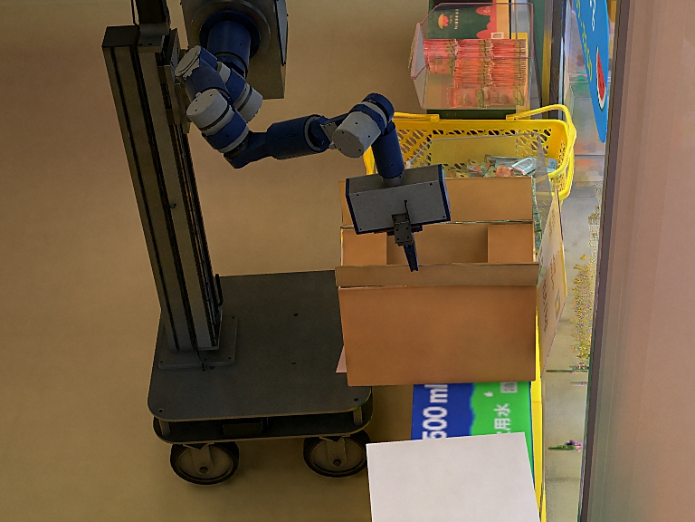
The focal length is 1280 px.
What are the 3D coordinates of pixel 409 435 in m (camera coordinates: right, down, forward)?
(0.170, 0.477, 3.510)

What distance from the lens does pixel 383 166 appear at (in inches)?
77.40

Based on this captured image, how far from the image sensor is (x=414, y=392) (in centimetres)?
240.1

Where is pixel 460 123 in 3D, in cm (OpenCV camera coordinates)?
(27.2, -33.1, 309.5)

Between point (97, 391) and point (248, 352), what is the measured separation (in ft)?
2.15

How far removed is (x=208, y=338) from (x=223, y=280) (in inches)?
12.64

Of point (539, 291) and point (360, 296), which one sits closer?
point (360, 296)

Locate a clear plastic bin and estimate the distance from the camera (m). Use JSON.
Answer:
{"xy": [499, 91], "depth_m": 3.021}

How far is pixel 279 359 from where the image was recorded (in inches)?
128.26

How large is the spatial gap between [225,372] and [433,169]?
1.37m

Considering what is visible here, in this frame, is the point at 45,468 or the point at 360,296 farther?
the point at 45,468

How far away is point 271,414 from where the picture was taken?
311.9 cm

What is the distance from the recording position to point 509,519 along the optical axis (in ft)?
7.10

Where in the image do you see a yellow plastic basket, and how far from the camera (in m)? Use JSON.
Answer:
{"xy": [562, 128], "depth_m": 3.069}

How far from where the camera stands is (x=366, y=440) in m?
3.32

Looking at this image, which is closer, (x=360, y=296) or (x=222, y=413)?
(x=360, y=296)

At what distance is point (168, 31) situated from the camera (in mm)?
2700

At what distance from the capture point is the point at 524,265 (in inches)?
85.01

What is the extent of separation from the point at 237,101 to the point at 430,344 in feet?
1.86
